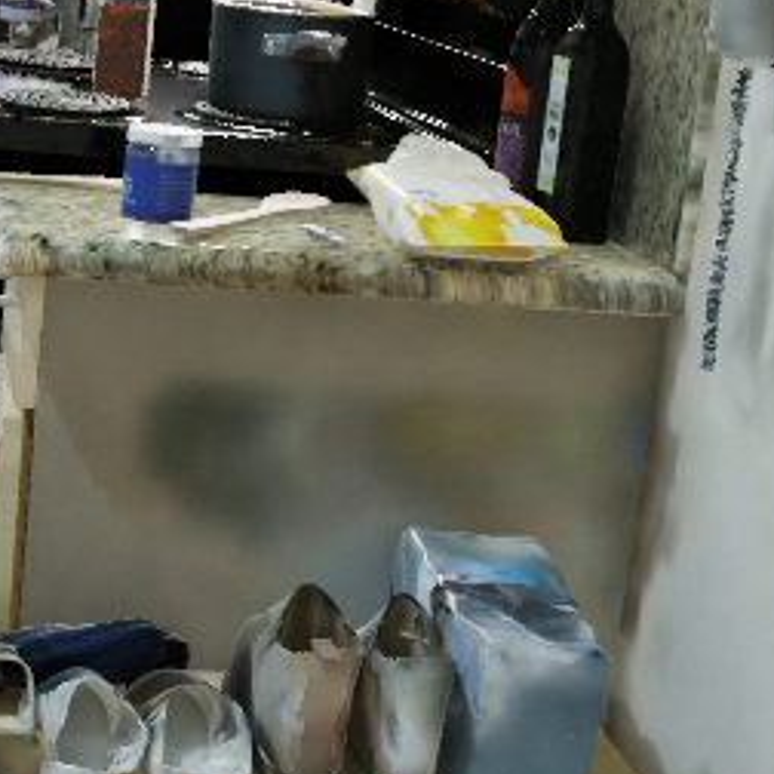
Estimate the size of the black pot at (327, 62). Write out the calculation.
Real size ≈ 16.9 cm
Edge pixels: (209, 58), (368, 74)
Size in the image = √((368 - 209)² + (74 - 58)²) = 160 px
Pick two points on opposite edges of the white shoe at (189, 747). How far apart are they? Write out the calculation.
Real size ≈ 8.7 cm
Edge pixels: (144, 751), (251, 742)
Size in the image = √((251 - 144)² + (751 - 742)²) = 107 px
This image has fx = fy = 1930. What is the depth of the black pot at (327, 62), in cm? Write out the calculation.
Depth = focal length · real size / size in the image = 1930 · 16.9 / 160 = 203.9 cm
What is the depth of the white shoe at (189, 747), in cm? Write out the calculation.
Depth = focal length · real size / size in the image = 1930 · 8.7 / 107 = 156.9 cm
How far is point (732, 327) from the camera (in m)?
1.635
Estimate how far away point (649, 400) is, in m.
1.790
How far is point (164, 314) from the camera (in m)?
1.697
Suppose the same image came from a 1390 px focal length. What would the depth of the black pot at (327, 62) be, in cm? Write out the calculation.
Depth = focal length · real size / size in the image = 1390 · 16.9 / 160 = 146.8 cm
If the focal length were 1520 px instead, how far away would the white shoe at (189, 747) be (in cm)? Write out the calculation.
Depth = focal length · real size / size in the image = 1520 · 8.7 / 107 = 123.6 cm
